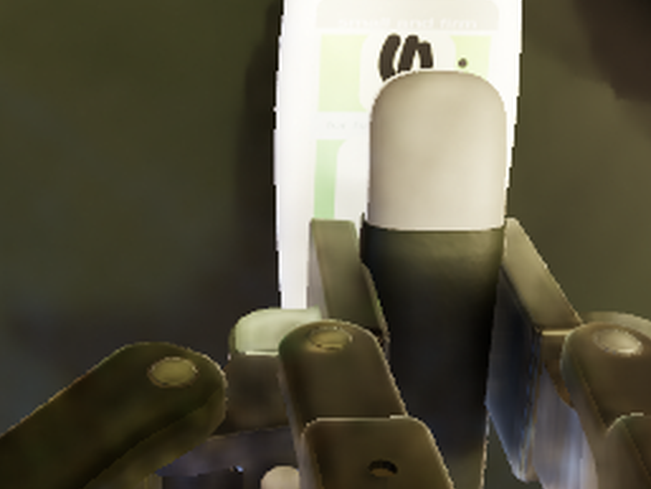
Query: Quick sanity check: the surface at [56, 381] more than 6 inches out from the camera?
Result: Yes
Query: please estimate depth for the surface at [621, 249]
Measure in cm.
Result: 24.7
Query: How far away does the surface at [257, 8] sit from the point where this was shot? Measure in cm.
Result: 22.2
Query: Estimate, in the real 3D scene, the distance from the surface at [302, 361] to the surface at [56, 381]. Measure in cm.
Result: 14.4
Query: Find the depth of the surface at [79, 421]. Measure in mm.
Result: 111
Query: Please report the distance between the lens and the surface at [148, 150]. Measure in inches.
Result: 9.1
